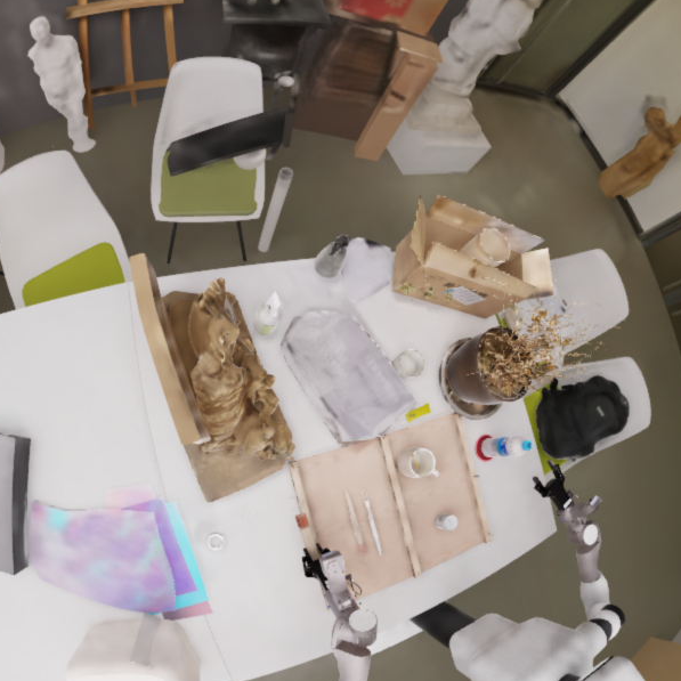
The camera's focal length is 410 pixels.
Weighing the purple iridescent sheet at (144, 577) against point (387, 503) for camera distance, the nearer is the purple iridescent sheet at (144, 577).
Looking at the plant pot at (481, 367) and the golden-brown sculpted model at (238, 392), the one further back is the plant pot.
Measured from the camera, point (140, 520) is 35.4 inches away.
Of point (293, 324) and point (156, 362), the shallower in depth is point (156, 362).
